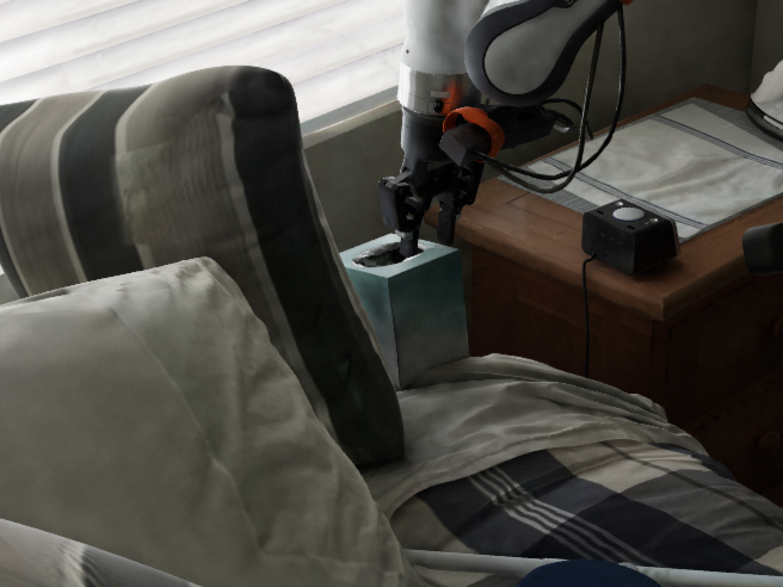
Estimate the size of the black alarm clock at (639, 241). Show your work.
Real span: about 12.6 cm
Edges: (583, 216), (673, 257)
Span in the image = sqrt((673 - 583)^2 + (257 - 216)^2) = 99 px
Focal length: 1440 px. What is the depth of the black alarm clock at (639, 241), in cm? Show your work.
Distance = focal length * real span / span in the image = 1440 * 12.6 / 99 = 183.3 cm
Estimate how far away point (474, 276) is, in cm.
214.4
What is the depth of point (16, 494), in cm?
97.4
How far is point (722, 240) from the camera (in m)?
1.93
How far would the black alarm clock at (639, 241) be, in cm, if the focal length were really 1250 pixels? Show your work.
Distance = focal length * real span / span in the image = 1250 * 12.6 / 99 = 159.1 cm
